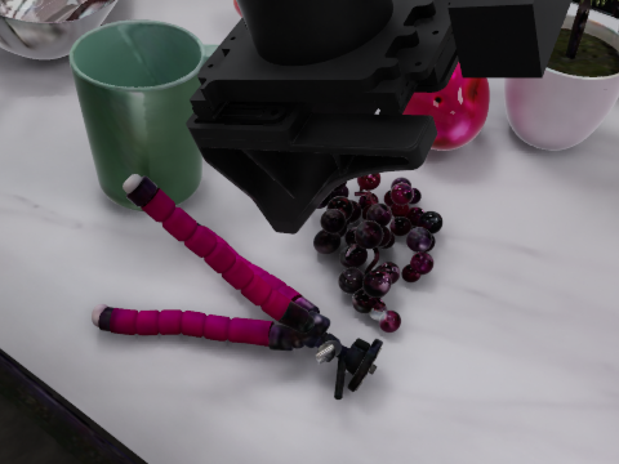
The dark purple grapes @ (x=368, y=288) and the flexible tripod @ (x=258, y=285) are 8.2 cm apart.
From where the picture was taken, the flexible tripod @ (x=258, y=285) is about 45.3 cm away.
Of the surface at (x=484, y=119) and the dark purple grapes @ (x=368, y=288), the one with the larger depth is the surface at (x=484, y=119).
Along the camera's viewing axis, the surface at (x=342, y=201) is 54.1 cm out.
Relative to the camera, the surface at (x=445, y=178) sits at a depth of 62.2 cm.
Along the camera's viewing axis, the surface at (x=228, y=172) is 34.6 cm out.
